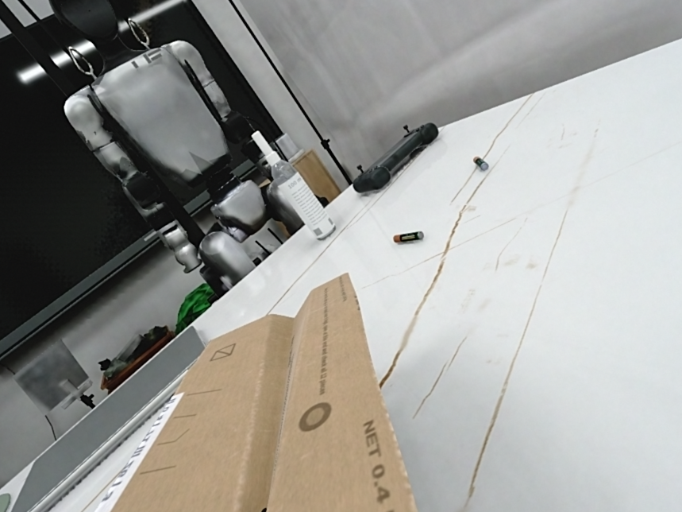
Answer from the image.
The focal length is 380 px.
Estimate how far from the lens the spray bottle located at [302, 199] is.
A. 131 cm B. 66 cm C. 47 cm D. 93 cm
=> B.
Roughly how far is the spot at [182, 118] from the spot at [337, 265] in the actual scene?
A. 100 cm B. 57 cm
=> B.
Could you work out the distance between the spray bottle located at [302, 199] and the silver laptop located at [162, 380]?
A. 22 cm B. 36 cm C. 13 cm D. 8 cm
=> B.
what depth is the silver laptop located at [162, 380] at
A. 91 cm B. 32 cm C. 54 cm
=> C.
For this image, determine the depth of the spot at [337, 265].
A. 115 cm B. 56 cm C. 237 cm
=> B.
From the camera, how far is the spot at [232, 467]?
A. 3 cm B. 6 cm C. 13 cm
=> C.
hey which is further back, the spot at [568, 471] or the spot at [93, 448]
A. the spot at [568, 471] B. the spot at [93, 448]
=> B.
